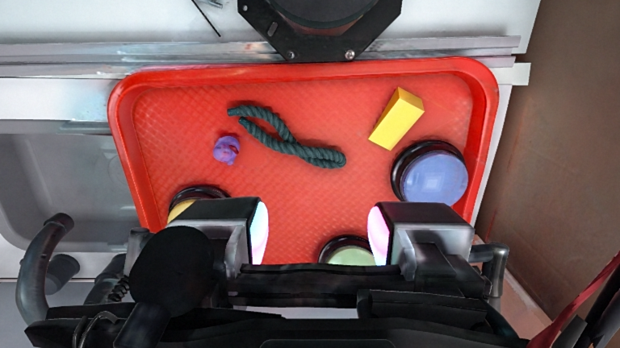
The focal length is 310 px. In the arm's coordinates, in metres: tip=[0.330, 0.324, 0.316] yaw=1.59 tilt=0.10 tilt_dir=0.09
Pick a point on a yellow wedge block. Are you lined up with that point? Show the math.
Yellow wedge block: at (391, 118)
Going straight down, the gripper lands at: (311, 107)
Error right in the picture ≈ 0.085 m
Error up in the picture ≈ -0.009 m
Picture right, in the arm's axes = (cos(yaw), sin(yaw)) = (cos(1.59), sin(1.59)) = (-0.019, 1.000)
Picture up, in the arm's axes = (-sin(yaw), cos(yaw)) = (-1.000, -0.019)
Move = error right * picture right + error up * picture up = 0.085 * (-0.019, 1.000) + (-0.009) * (-1.000, -0.019) = (0.007, 0.085) m
New position = tip + move = (0.330, 0.324) + (0.007, 0.085) = (0.337, 0.409) m
Distance to move = sqrt(0.007^2 + 0.085^2) = 0.085 m
Lined up (within 0.02 m)? 0.085 >= 0.02, so no
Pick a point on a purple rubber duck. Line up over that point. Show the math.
Purple rubber duck: at (228, 145)
Going straight down, the gripper lands at: (311, 107)
Error right in the picture ≈ -0.090 m
Error up in the picture ≈ -0.035 m
Picture right, in the arm's axes = (cos(yaw), sin(yaw)) = (cos(1.59), sin(1.59)) = (-0.019, 1.000)
Picture up, in the arm's axes = (-sin(yaw), cos(yaw)) = (-1.000, -0.019)
Move = error right * picture right + error up * picture up = -0.090 * (-0.019, 1.000) + (-0.035) * (-1.000, -0.019) = (0.037, -0.089) m
New position = tip + move = (0.330, 0.324) + (0.037, -0.089) = (0.367, 0.235) m
Distance to move = sqrt(0.037^2 + (-0.089)^2) = 0.096 m
Lined up before moving (within 0.02 m)? 0.096 >= 0.02, so no
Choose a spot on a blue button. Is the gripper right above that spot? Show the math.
Blue button: at (429, 168)
Going straight down, the gripper lands at: (311, 107)
Error right in the picture ≈ 0.126 m
Error up in the picture ≈ -0.057 m
Picture right, in the arm's axes = (cos(yaw), sin(yaw)) = (cos(1.59), sin(1.59)) = (-0.019, 1.000)
Picture up, in the arm's axes = (-sin(yaw), cos(yaw)) = (-1.000, -0.019)
Move = error right * picture right + error up * picture up = 0.126 * (-0.019, 1.000) + (-0.057) * (-1.000, -0.019) = (0.055, 0.127) m
New position = tip + move = (0.330, 0.324) + (0.055, 0.127) = (0.385, 0.451) m
Distance to move = sqrt(0.055^2 + 0.127^2) = 0.138 m
Lined up (within 0.02 m)? 0.138 >= 0.02, so no
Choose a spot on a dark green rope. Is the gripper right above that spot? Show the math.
Dark green rope: at (340, 161)
Going straight down, the gripper lands at: (311, 107)
Error right in the picture ≈ 0.033 m
Error up in the picture ≈ -0.059 m
Picture right, in the arm's axes = (cos(yaw), sin(yaw)) = (cos(1.59), sin(1.59)) = (-0.019, 1.000)
Picture up, in the arm's axes = (-sin(yaw), cos(yaw)) = (-1.000, -0.019)
Move = error right * picture right + error up * picture up = 0.033 * (-0.019, 1.000) + (-0.059) * (-1.000, -0.019) = (0.058, 0.034) m
New position = tip + move = (0.330, 0.324) + (0.058, 0.034) = (0.388, 0.358) m
Distance to move = sqrt(0.058^2 + 0.034^2) = 0.067 m
Lined up (within 0.02 m)? 0.067 >= 0.02, so no
